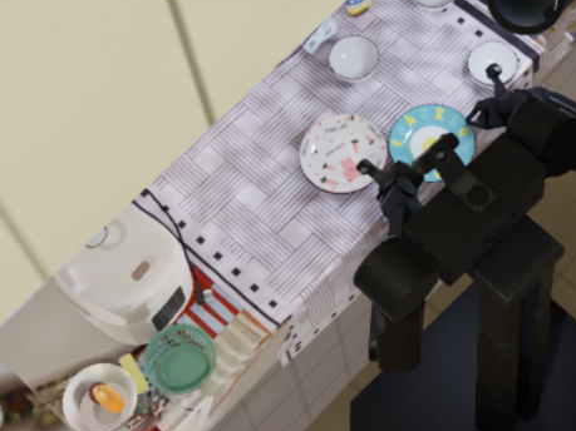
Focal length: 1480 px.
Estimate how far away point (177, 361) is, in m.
3.119
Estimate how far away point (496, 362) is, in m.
3.056
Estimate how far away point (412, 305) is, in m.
2.660
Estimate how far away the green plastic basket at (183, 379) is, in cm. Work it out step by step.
Actual span ~ 14.9 cm
Edges: (143, 358), (215, 358)
Apparent span = 215 - 143 = 72 px
Depth = focal length * actual span / apparent span = 1480 * 14.9 / 72 = 306.3 cm
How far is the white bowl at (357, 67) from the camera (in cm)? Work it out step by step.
Actual span ~ 11.6 cm
Edges: (328, 58), (378, 58)
Apparent span = 378 - 328 = 50 px
Depth = focal length * actual span / apparent span = 1480 * 11.6 / 50 = 343.4 cm
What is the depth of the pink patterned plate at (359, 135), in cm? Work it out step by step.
Actual span ~ 19.7 cm
Edges: (298, 153), (386, 153)
Apparent span = 386 - 298 = 88 px
Depth = focal length * actual span / apparent span = 1480 * 19.7 / 88 = 331.3 cm
